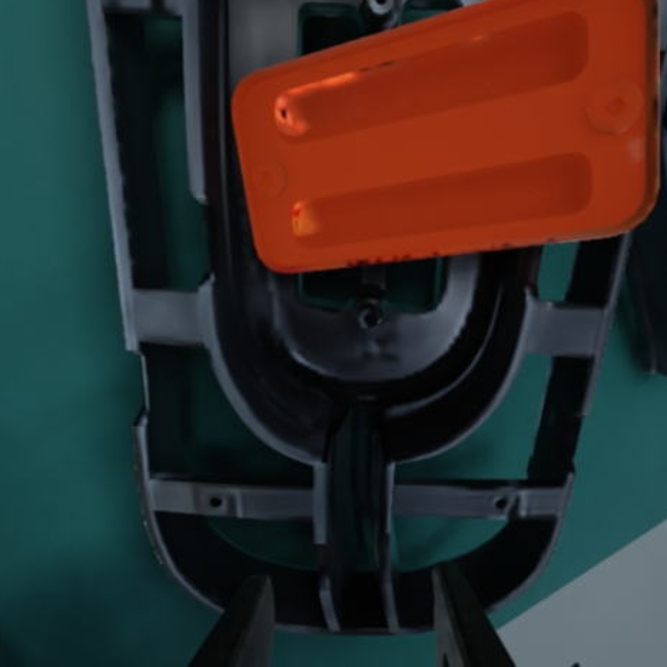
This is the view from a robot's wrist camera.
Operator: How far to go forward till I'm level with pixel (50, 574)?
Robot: 1.6 cm
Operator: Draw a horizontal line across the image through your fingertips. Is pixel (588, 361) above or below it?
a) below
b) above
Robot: b
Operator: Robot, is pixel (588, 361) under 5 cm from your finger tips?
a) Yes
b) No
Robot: b
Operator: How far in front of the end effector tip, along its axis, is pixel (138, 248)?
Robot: 1.6 cm
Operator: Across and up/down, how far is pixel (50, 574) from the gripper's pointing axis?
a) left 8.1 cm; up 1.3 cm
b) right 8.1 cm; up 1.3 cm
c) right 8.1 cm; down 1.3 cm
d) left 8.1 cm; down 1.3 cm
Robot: d
